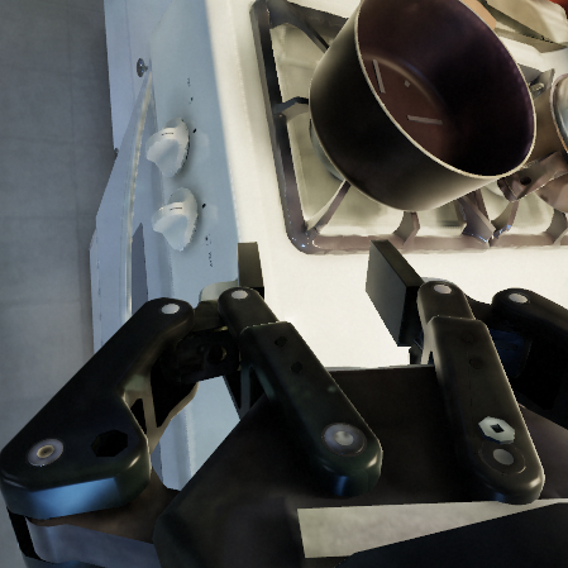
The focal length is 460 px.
Operator: Q: distance between the black saucepan located at (373, 158) and the stove knob located at (171, 148) in inches?
Robot: 7.4 inches.
Operator: Please tell me the depth of the surface at (357, 214) as seen from the camera. I need it in inches.
Robot: 18.4 inches.
Operator: Distance from the surface at (282, 375) to the burner grate located at (411, 243) in inches?
Robot: 14.4 inches.
Operator: camera to the stove knob located at (171, 148) distance pls
I need it in inches.
Robot: 16.5 inches.
Operator: Is it the black saucepan located at (373, 158) or the burner grate located at (411, 243) that's farther from the camera?
Robot: The burner grate.
